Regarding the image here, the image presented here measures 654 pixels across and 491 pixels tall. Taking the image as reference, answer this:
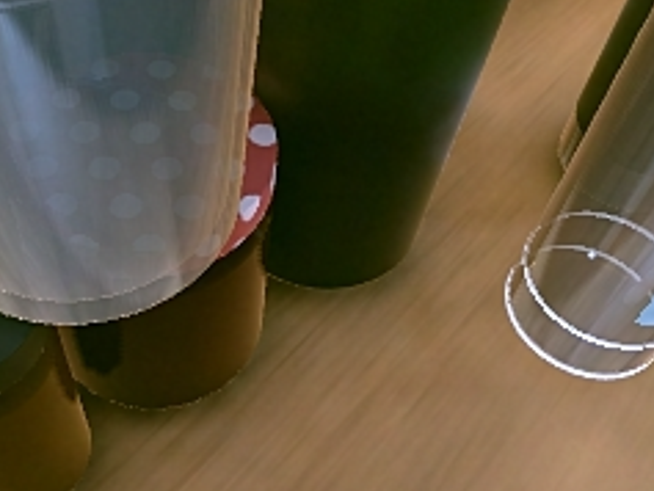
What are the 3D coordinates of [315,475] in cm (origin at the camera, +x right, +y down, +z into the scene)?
(-0.4, 6.8, 23.2)

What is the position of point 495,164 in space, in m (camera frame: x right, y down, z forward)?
(0.066, -0.032, 0.318)

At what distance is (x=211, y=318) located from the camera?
0.20 meters

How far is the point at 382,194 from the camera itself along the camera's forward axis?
229 mm

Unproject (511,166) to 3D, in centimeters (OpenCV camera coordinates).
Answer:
(7.2, -3.1, 31.8)

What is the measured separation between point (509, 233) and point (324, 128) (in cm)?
11.8

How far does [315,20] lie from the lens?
0.18m

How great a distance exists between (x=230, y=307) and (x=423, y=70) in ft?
0.26

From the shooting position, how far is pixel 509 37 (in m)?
0.37

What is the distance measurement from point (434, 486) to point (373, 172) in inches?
3.73

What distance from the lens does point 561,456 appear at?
24.5cm

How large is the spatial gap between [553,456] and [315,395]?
0.244 ft

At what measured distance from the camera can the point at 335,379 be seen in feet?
0.83

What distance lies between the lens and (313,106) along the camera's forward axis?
19.9cm

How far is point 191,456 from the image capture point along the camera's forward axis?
0.757 ft

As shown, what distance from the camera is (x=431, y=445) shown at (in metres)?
0.24
